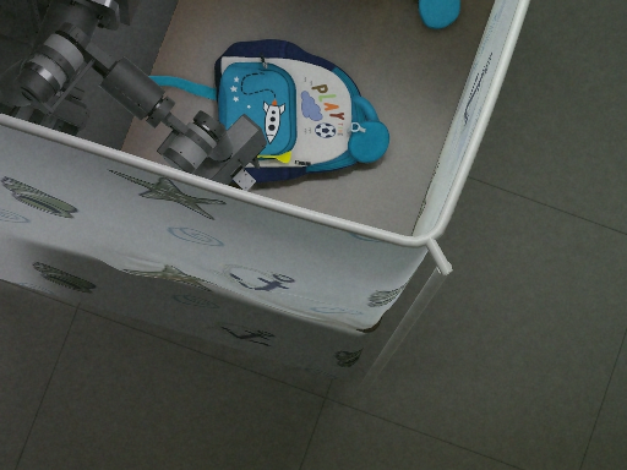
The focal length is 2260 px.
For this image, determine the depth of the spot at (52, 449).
Somewhere near 16.7ft.
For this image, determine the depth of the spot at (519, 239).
Somewhere near 17.2ft.
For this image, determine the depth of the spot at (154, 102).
Somewhere near 12.4ft.
